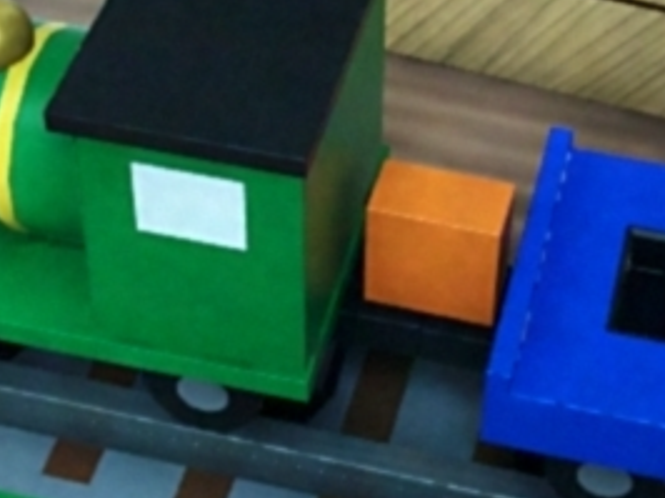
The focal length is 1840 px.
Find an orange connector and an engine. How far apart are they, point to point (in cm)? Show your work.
Orange connector: pixel (461, 241), depth ≈ 29.2 cm
Engine: pixel (11, 168), depth ≈ 29.0 cm
Difference across the image ≈ 7.2 cm
Depth difference = 29.2 − 29.0 = 0.2 cm
Total distance = √(difference across the image² + depth difference²) = √(7.2² + 0.2²) = 7.2 cm
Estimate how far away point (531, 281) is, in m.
0.290
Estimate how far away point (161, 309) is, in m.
0.289
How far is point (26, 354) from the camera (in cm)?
33.9
